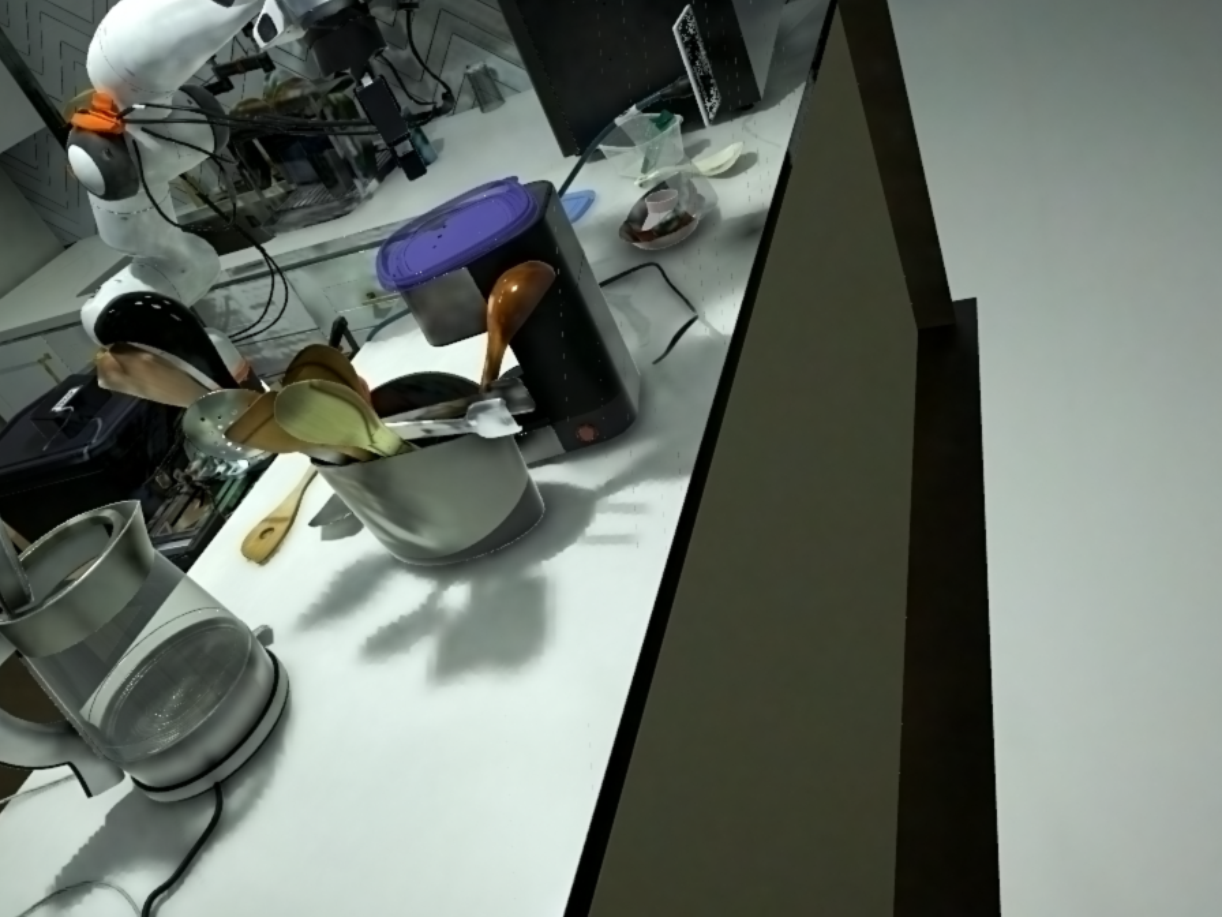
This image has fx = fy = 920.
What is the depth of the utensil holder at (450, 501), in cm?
92.0
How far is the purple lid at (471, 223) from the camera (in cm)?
88.8
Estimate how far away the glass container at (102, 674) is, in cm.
81.0
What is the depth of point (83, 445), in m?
1.55
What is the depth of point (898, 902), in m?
1.37
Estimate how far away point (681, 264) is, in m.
1.24
